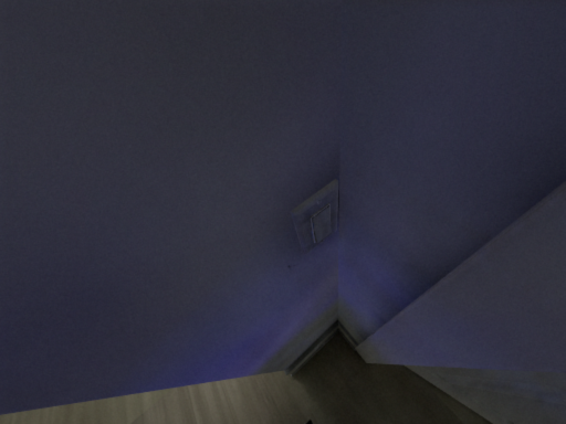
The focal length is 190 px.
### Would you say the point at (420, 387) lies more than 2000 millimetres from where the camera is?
No.

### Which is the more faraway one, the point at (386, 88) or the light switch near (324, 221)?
The light switch near (324, 221).

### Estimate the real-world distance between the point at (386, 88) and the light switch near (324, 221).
162 millimetres.

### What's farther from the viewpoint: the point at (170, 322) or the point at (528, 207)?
The point at (170, 322).

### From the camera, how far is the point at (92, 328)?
152 millimetres.

